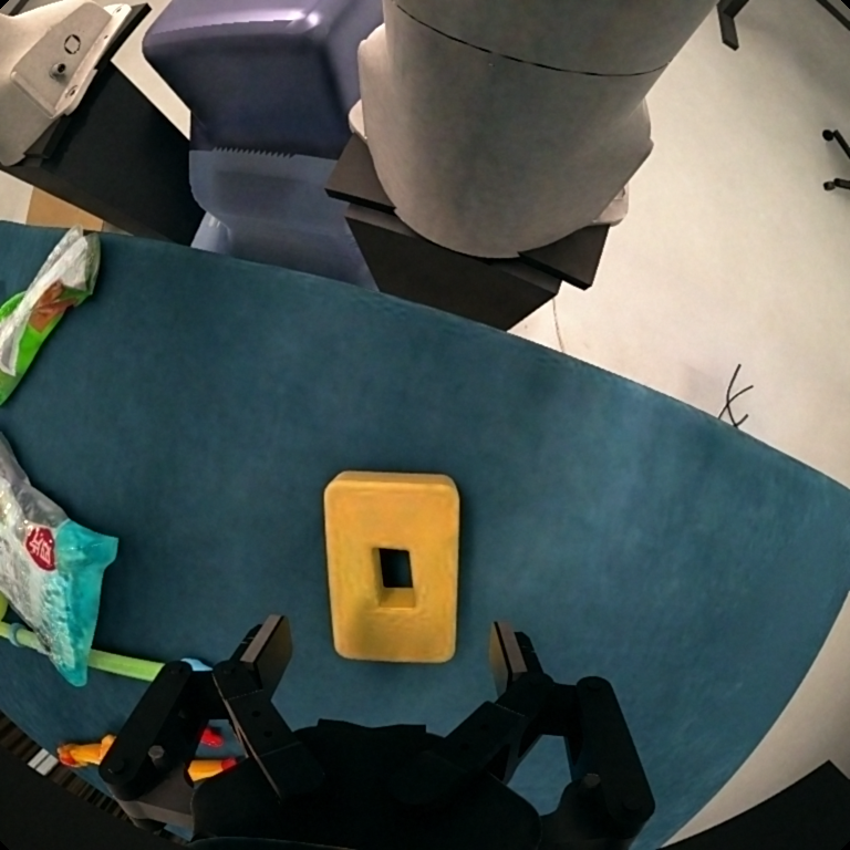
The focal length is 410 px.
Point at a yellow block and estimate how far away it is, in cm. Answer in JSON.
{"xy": [422, 618], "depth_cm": 21.5}
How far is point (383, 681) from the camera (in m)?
0.250
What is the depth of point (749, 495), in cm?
23.9
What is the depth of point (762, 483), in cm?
23.9
